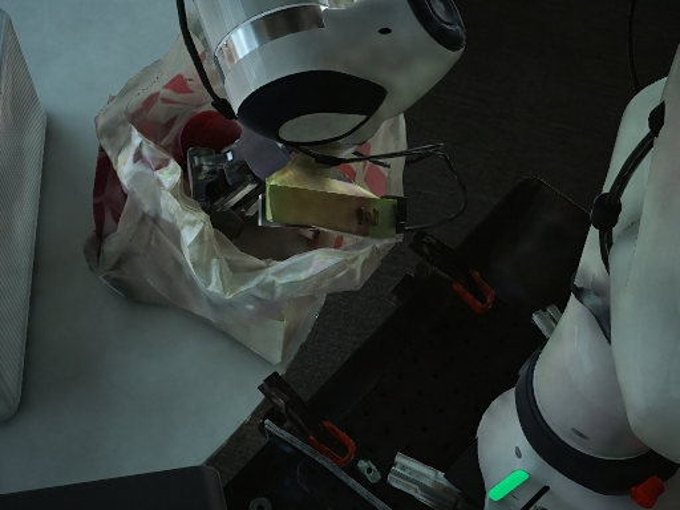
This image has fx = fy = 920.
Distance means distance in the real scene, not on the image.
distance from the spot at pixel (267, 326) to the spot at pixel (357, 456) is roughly 14.4 cm
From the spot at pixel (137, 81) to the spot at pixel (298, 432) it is 35.1 cm.
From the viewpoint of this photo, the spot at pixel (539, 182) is 104.7 cm away.
